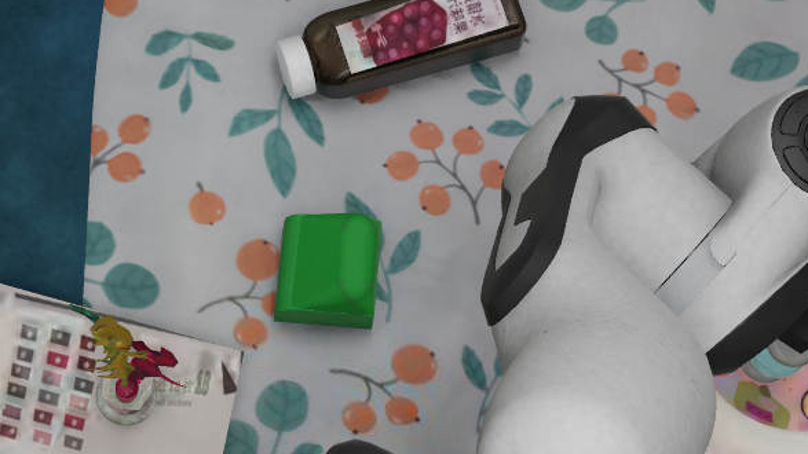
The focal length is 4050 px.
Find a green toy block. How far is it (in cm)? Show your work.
Position in the image: (328, 262)
Edges: (323, 325), (333, 213)
Size in the image = √((333 − 323)² + (325 − 213)²) = 112 px
Real size ≈ 7.9 cm
Distance = focal length × real size ÷ size in the image = 4050 × 7.9 ÷ 112 = 285.7 cm
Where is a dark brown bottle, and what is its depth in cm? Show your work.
Position in the image: (423, 13)
Edges: (311, 62), (520, 4)
Size in the image = √((520 − 311)² + (62 − 4)²) = 217 px
Real size ≈ 14.6 cm
Distance = focal length × real size ÷ size in the image = 4050 × 14.6 ÷ 217 = 272.5 cm
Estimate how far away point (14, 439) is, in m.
2.646
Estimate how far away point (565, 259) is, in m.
2.137
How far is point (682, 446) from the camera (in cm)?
203.2
